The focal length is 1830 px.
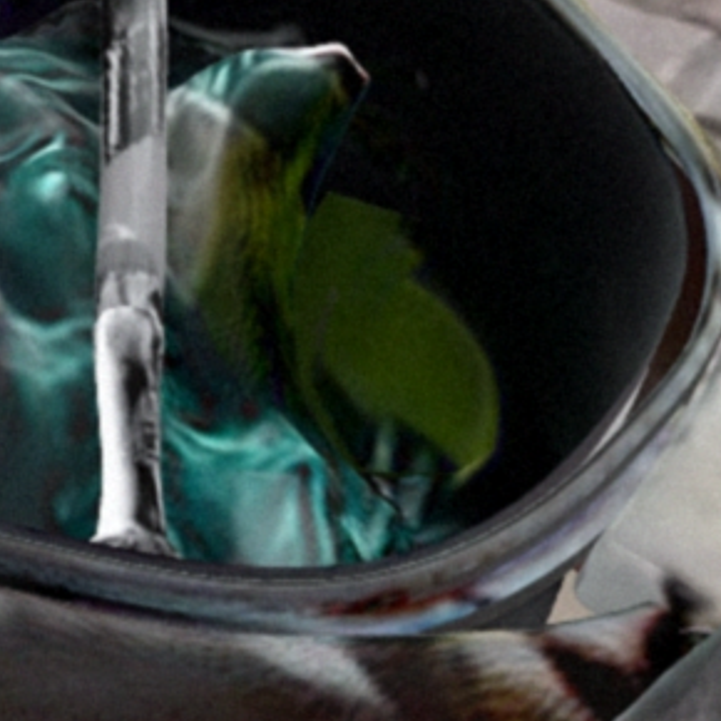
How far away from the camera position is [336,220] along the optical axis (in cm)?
47.1

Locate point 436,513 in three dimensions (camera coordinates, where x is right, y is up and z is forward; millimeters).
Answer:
(19, -38, 463)

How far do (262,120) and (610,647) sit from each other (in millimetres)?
161

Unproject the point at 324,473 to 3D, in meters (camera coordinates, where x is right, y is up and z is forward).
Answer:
(-0.008, -0.026, 0.423)

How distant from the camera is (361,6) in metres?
0.46

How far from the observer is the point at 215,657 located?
0.30 m

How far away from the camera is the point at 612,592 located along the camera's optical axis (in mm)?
324

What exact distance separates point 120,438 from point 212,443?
0.07 metres

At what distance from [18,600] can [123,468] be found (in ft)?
0.17

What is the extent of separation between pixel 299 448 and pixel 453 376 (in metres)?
0.07

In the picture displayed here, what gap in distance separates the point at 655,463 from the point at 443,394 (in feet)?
0.47

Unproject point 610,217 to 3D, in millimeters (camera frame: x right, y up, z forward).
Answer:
(55, 32, 408)

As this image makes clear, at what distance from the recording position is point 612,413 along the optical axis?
0.34 m

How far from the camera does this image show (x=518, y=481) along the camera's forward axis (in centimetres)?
47.1

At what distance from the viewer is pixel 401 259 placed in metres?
0.48

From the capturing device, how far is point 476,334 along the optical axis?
1.577ft

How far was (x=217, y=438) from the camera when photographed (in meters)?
0.41
